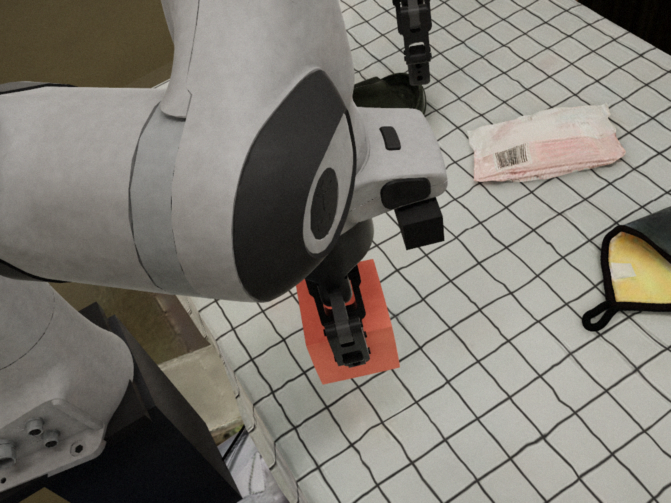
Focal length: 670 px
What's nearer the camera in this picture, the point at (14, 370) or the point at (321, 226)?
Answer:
It looks like the point at (321, 226) is nearer.
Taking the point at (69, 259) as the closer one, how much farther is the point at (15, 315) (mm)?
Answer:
Close to 266 millimetres.
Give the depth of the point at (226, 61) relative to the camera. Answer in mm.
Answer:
Somewhere near 276 millimetres.
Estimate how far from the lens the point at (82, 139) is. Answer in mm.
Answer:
Close to 282 millimetres.
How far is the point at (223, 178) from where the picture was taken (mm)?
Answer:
261 millimetres, roughly.
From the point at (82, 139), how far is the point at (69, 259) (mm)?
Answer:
Somewhere around 54 millimetres.
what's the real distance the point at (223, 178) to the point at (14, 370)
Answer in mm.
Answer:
Somewhere around 429 millimetres.
